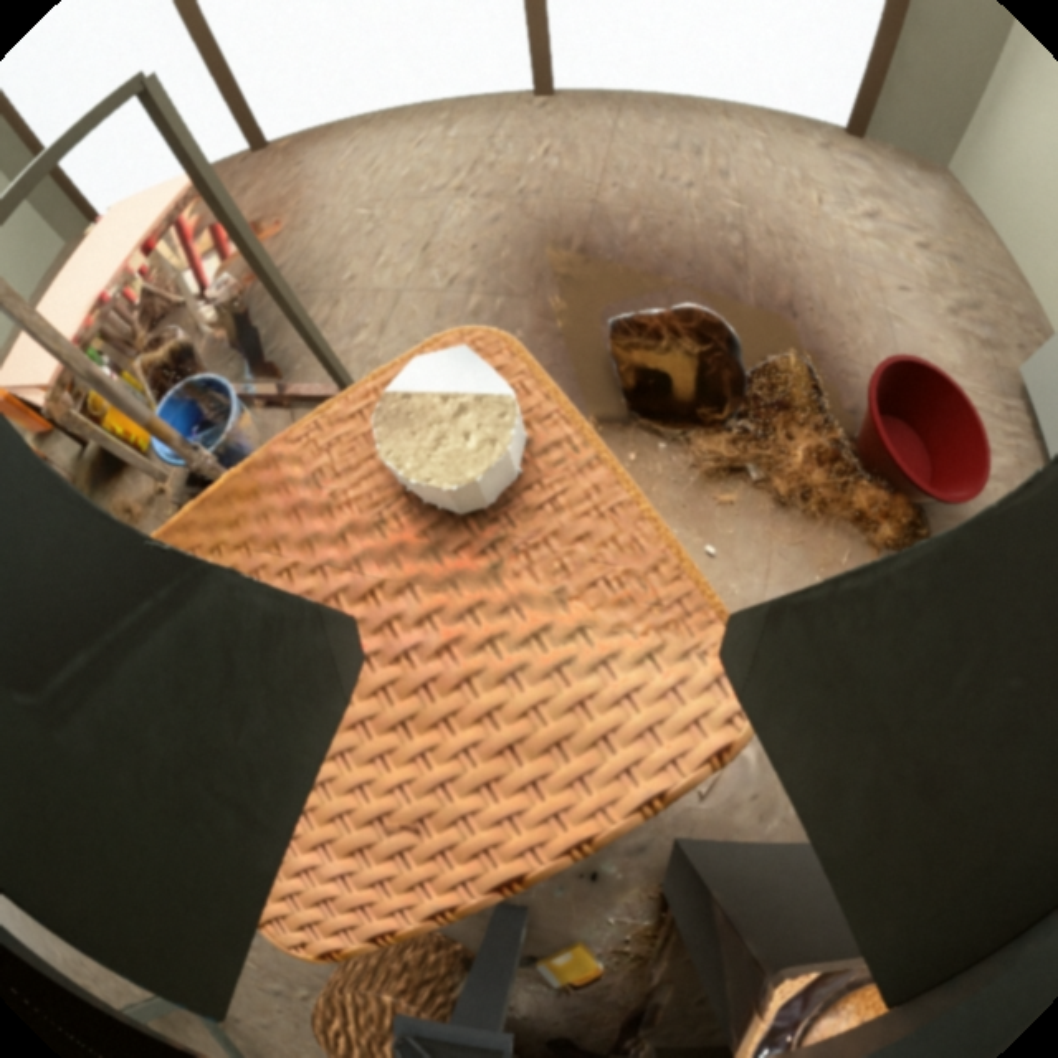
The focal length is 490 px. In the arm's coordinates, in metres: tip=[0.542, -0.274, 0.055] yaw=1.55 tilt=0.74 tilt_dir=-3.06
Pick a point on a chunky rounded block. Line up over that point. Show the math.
Chunky rounded block: pixel (442, 455)
Where the gripper would land: (560, 647)
Gap right in the image ≈ -0.048 m
Gap up in the image ≈ 0.077 m
Image right, in the arm's axes = (cos(yaw), sin(yaw)) = (cos(1.55), sin(1.55)) = (0.021, 1.000)
Image up, in the arm's axes = (-sin(yaw), cos(yaw)) = (-1.000, 0.021)
Move = gap right × image right + gap up × image up = -0.048 × (0.021, 1.000) + 0.077 × (-1.000, 0.021) = (-0.078, -0.046) m
Target = tip + move = (0.542, -0.274) + (-0.078, -0.046) = (0.464, -0.320) m
Length of the move = √((-0.078)² + (-0.046)²) = 0.091 m
Already lined up (within 0.02 m)? 0.091 ≥ 0.02, so no
